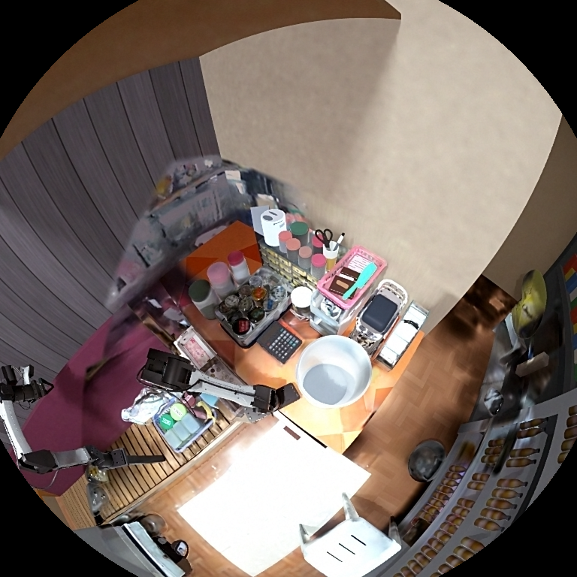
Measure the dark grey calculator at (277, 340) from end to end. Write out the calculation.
Real size ≈ 14.3 cm
Opposite edges: (265, 330), (293, 353)
Apparent size = √((293 - 265)² + (353 - 330)²) = 36 px
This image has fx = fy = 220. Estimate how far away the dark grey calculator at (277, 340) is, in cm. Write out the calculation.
Distance from the camera = focal length · real size / apparent size = 220 · 14.3 / 36 = 87.4 cm
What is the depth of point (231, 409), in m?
0.77
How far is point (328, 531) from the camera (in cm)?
63.5
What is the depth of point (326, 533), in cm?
62.9
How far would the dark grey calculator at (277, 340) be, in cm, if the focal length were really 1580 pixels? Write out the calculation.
Distance from the camera = focal length · real size / apparent size = 1580 · 14.3 / 36 = 627.6 cm
